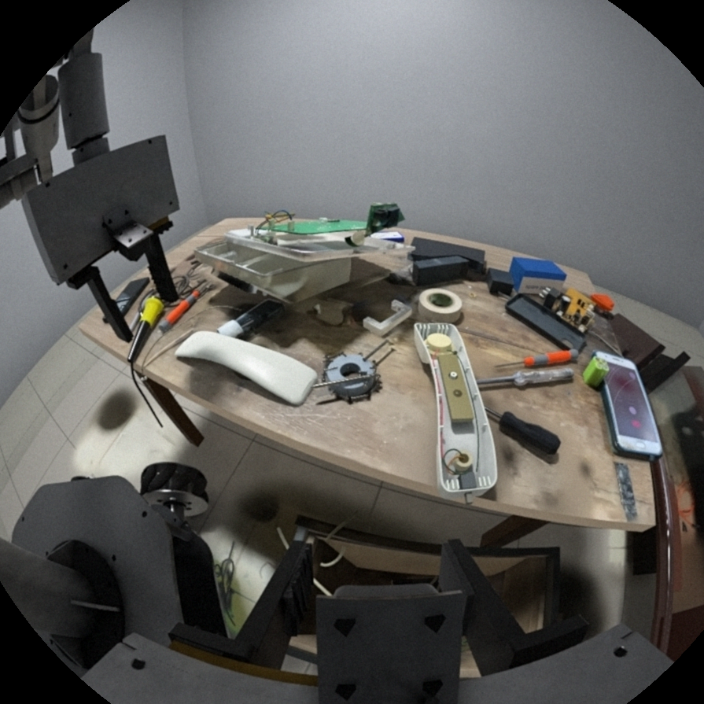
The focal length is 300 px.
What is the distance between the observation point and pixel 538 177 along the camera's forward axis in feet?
4.181

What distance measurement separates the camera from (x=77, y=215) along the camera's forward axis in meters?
0.146

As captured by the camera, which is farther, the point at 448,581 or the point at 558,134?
the point at 558,134

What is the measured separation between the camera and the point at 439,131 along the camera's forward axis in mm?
1338

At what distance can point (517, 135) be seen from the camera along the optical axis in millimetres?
1166

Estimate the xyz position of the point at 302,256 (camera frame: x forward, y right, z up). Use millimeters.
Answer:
(294, -52, 99)

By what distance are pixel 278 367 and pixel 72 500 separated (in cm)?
57.2

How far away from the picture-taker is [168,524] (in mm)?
418

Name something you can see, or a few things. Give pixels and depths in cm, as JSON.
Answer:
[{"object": "white handset base shell", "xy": [473, 481], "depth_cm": 20.5}, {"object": "yellow power board", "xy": [572, 308], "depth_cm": 39.8}, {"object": "smartphone", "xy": [635, 444], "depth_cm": 21.1}, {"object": "dark grey phone case", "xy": [558, 333], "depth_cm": 36.4}, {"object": "yellow black soldering iron", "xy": [150, 306], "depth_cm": 40.7}, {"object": "black handled screwdriver", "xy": [540, 440], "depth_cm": 22.9}]

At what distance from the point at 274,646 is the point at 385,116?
201.2 centimetres

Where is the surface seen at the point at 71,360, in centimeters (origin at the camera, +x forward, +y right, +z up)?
(114.2, -157.4, -3.6)

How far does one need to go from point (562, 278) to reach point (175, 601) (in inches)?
32.14

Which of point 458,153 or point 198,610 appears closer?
point 198,610

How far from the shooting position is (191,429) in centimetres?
77.5

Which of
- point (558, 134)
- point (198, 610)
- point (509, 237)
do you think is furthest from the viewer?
point (509, 237)

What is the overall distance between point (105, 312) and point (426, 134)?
1820mm

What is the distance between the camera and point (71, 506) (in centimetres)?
34.9

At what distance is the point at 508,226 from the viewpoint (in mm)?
1558
